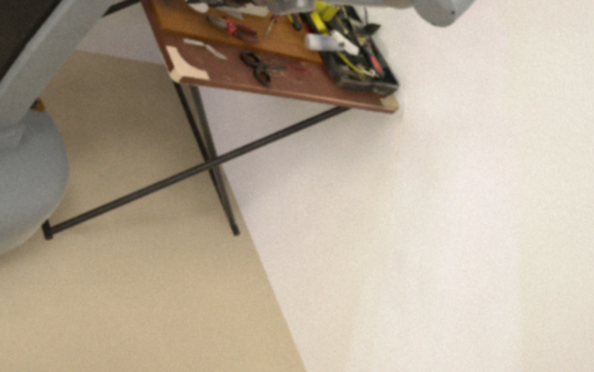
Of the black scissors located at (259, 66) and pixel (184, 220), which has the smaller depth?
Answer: the black scissors located at (259, 66)
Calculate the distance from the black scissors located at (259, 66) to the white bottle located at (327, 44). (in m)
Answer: 0.26 m
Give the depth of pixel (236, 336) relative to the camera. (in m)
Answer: 2.22 m
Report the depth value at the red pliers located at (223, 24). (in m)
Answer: 1.70 m
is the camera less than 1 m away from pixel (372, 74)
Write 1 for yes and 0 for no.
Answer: 0
